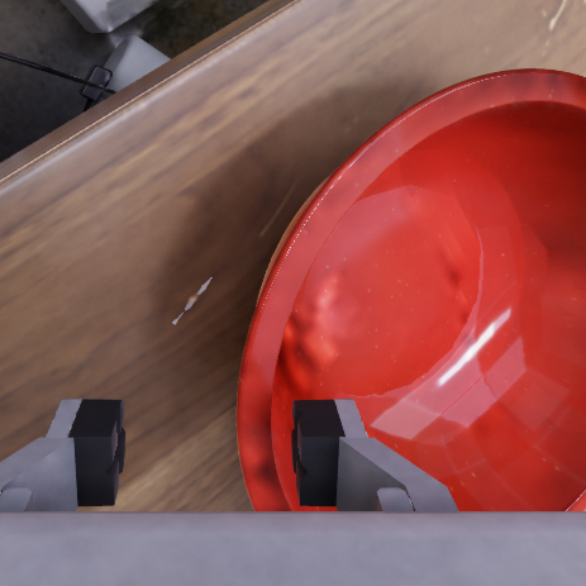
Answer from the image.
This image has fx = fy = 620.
Query: Depth-wise, which is further back, the surface at (x=585, y=341) or the surface at (x=438, y=122)?
Result: The surface at (x=585, y=341).
Query: Depth-wise, which is further back, the surface at (x=438, y=552) or the surface at (x=389, y=366)?
Result: The surface at (x=389, y=366).
Query: Depth-wise, which is further back, the surface at (x=309, y=522) or the surface at (x=63, y=318)?
Result: The surface at (x=63, y=318).
Query: Checking: how far is the surface at (x=222, y=552) from my camera right now?
Result: 100 mm.
Query: Please give distance of the surface at (x=438, y=552) from the surface at (x=222, y=552).
Result: 32 mm.
